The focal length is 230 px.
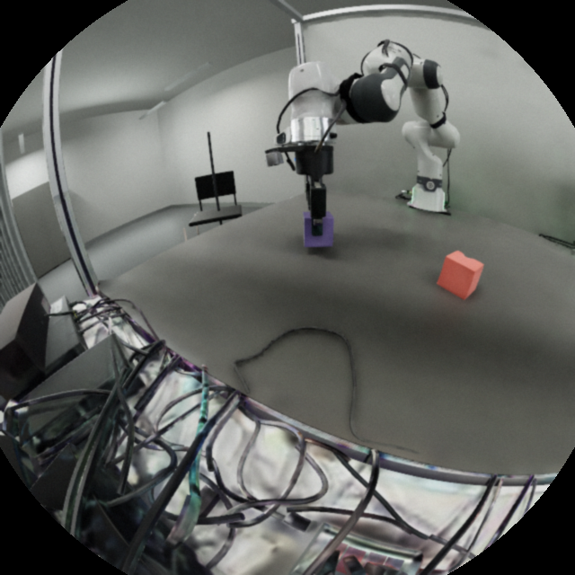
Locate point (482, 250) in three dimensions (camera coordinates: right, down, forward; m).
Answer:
(0.558, -0.106, 0.471)

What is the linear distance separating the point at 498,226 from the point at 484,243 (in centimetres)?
41.4

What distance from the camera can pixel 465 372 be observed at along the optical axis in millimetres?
192

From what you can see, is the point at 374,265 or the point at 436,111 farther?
the point at 436,111

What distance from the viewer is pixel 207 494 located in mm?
113

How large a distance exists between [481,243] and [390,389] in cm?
63.1

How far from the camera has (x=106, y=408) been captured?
0.406 ft

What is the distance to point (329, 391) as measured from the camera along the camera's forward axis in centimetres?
20.5

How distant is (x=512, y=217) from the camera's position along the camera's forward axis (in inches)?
28.48

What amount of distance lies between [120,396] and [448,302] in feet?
1.450

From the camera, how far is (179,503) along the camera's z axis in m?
0.112

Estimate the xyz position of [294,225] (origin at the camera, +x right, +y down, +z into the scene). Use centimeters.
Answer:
(2.0, -18.2, 65.5)

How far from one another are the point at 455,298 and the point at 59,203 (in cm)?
79.2

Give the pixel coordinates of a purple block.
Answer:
(326, 220)

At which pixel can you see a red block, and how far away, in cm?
(455, 271), 30.7 cm

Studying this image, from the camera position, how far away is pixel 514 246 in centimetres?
50.1

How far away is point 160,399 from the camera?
206 mm

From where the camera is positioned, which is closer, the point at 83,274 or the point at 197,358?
the point at 197,358

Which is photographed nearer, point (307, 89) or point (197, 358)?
point (197, 358)
